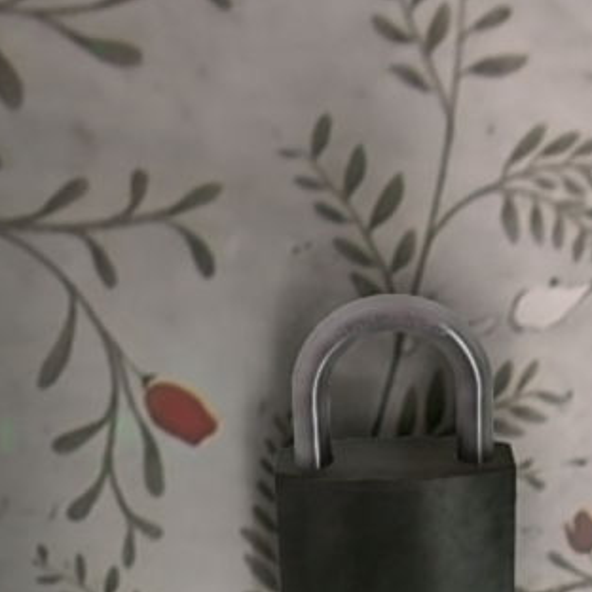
the black padlock at (361, 524) depth value - 166mm.
the black padlock at (361, 524) → the surface at (31, 169) length - 64mm.
est. distance the surface at (547, 40) to the surface at (439, 76) - 14mm.
camera-to-surface at (340, 380) distance - 174mm.
distance camera to the surface at (312, 446) - 166mm.
